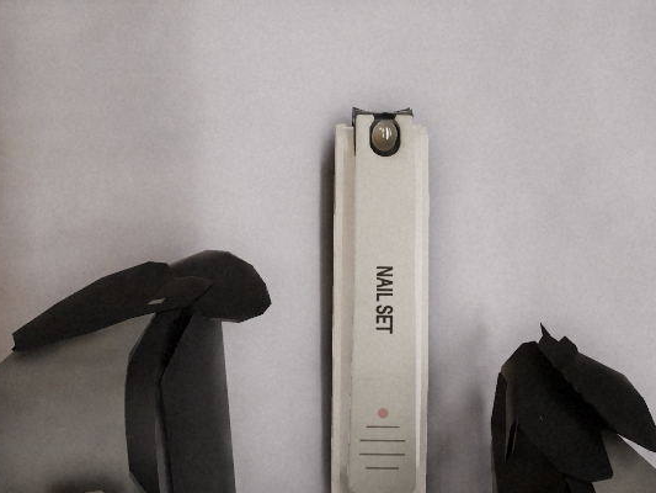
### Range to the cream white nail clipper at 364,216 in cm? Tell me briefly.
It's about 10.5 centimetres away.

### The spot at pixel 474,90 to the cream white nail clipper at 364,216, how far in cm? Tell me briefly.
I'd say 3.6 centimetres.

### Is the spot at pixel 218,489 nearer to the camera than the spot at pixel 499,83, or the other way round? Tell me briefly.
It looks like the spot at pixel 218,489 is nearer.

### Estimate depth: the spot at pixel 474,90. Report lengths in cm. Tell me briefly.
About 12.1 centimetres from the camera.

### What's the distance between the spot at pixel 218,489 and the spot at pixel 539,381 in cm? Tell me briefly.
approx 4.6 centimetres

